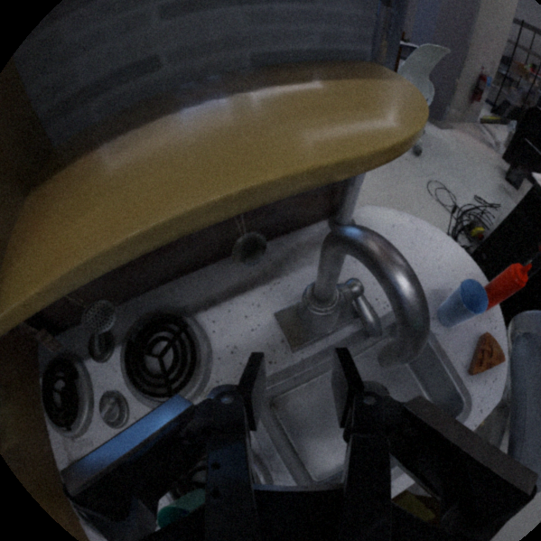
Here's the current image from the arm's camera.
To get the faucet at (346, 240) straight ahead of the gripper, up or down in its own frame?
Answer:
Up.
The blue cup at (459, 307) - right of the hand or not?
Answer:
Yes.
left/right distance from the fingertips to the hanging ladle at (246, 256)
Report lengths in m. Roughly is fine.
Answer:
0.06 m left.
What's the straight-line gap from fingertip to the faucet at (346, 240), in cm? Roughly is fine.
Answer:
7 cm.
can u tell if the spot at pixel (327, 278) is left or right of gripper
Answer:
Right.
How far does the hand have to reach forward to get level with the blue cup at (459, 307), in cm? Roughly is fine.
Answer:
12 cm.
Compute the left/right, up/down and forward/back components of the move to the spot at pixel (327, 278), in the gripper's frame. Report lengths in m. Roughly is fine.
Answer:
0.02 m right, then 0.03 m up, then 0.07 m forward.
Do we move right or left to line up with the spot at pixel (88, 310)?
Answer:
Left.
